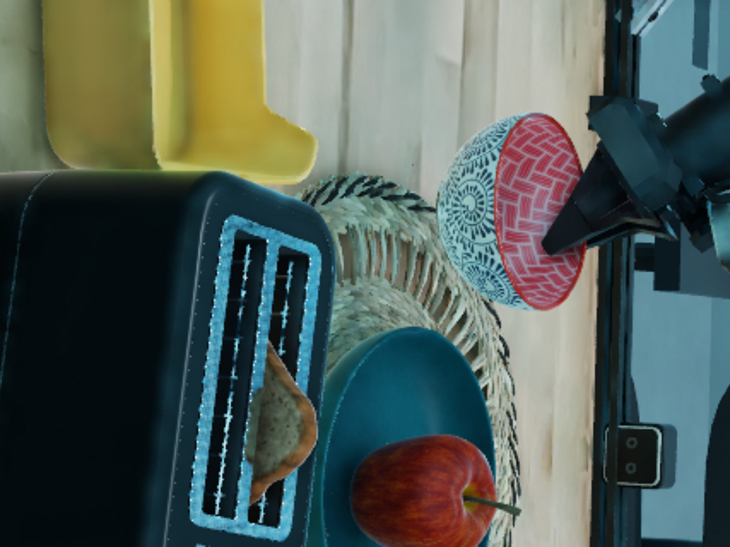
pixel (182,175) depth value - 119cm
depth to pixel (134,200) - 118cm
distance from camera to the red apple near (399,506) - 149cm
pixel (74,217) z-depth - 120cm
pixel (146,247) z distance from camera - 117cm
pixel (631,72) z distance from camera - 182cm
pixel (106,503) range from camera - 115cm
